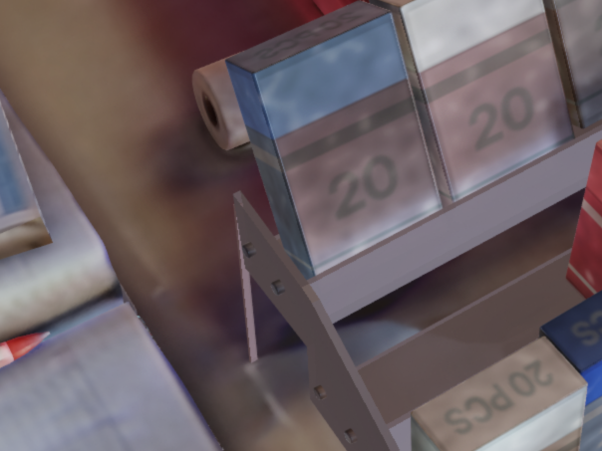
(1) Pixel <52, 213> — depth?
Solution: The distance between the camera and pixel <52, 213> comes out to 654 millimetres.
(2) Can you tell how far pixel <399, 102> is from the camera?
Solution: Measured from the camera, pixel <399, 102> is 557 millimetres away.
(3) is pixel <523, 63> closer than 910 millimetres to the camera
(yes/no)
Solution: yes
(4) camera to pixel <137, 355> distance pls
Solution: Relative to the camera, pixel <137, 355> sits at a depth of 632 millimetres.
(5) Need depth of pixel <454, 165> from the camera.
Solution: From the lens, pixel <454, 165> is about 574 millimetres away.
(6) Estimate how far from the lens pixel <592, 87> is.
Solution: The estimated depth of pixel <592, 87> from the camera is 592 millimetres.
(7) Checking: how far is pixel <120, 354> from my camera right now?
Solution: In this image, the depth of pixel <120, 354> is roughly 632 millimetres.
